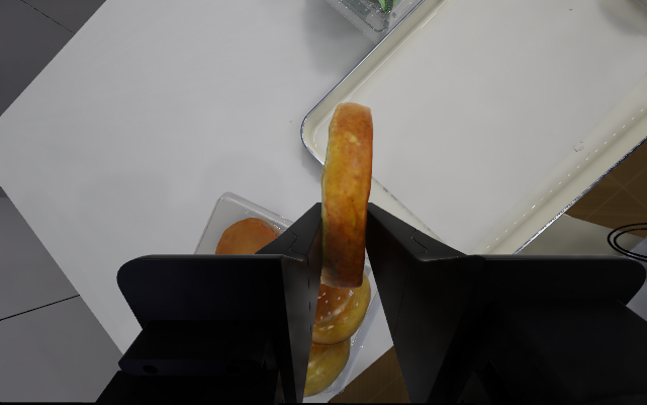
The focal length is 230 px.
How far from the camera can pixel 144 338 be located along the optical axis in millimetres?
41

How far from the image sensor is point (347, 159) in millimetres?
85

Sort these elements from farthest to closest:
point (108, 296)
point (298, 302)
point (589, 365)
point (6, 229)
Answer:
point (6, 229) → point (108, 296) → point (298, 302) → point (589, 365)

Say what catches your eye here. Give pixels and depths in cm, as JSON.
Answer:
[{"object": "plain hamburger bun", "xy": [342, 210], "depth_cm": 8.4}, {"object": "cream baking tray", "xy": [615, 135], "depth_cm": 24.5}]

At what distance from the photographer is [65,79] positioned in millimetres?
331

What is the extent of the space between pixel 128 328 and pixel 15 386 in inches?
16.21

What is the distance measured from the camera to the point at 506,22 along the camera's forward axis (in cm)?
26.1

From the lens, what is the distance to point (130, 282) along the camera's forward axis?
40 mm

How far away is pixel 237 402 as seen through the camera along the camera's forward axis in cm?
3.7

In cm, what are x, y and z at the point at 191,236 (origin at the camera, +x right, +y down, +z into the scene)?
(-17.2, 4.4, 30.0)

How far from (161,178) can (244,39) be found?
213mm

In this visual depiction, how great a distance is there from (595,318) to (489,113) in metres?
0.290

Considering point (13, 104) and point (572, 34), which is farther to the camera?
point (13, 104)

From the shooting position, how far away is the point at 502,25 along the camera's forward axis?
0.261 meters

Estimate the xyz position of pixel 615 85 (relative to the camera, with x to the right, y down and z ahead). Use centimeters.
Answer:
(31.2, -12.5, 24.6)

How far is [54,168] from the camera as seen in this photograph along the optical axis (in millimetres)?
328

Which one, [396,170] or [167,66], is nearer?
[396,170]

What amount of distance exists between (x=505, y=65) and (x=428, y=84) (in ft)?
0.281
